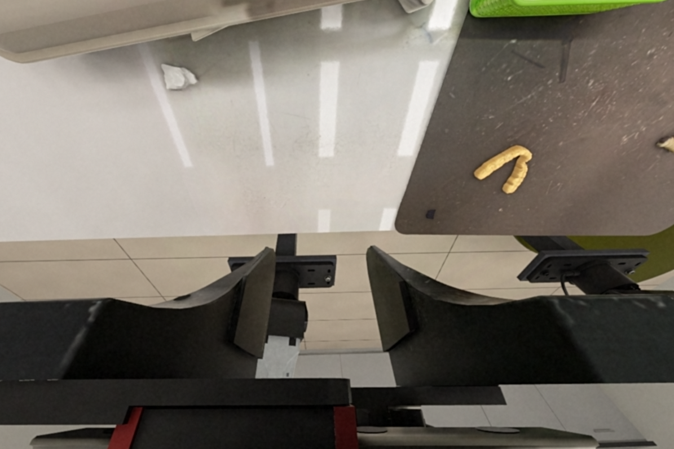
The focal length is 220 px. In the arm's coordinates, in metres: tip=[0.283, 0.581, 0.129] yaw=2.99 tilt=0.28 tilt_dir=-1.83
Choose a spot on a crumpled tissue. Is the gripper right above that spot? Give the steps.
Crumpled tissue: at (172, 81)
Spot straight below the gripper: (312, 149)
Offset right in the picture ≈ -0.141 m
Offset up in the picture ≈ 0.077 m
Picture right, in the arm's axes = (cos(yaw), sin(yaw)) = (cos(2.99), sin(2.99)) = (-0.989, 0.151)
Picture up, in the arm's axes = (-sin(yaw), cos(yaw)) = (-0.151, -0.989)
Move = offset right × picture right + offset up × picture up = -0.141 × (-0.989, 0.151) + 0.077 × (-0.151, -0.989) = (0.128, -0.097) m
Target = tip + move = (0.283, 0.581) + (0.128, -0.097) = (0.411, 0.484) m
Distance to move = √(0.128² + (-0.097)²) = 0.161 m
Lined up (within 0.02 m)? 0.161 ≥ 0.02, so no
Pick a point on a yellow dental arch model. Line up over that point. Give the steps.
Yellow dental arch model: at (521, 167)
Spot straight below the gripper: (312, 149)
Offset right in the picture ≈ 0.283 m
Offset up in the picture ≈ -0.031 m
Picture right, in the arm's axes = (cos(yaw), sin(yaw)) = (cos(2.99), sin(2.99)) = (-0.989, 0.151)
Picture up, in the arm's axes = (-sin(yaw), cos(yaw)) = (-0.151, -0.989)
Move = offset right × picture right + offset up × picture up = 0.283 × (-0.989, 0.151) + (-0.031) × (-0.151, -0.989) = (-0.275, 0.073) m
Target = tip + move = (0.283, 0.581) + (-0.275, 0.073) = (0.008, 0.654) m
Distance to move = √((-0.275)² + 0.073²) = 0.285 m
Lined up already (within 0.02 m)? 0.285 ≥ 0.02, so no
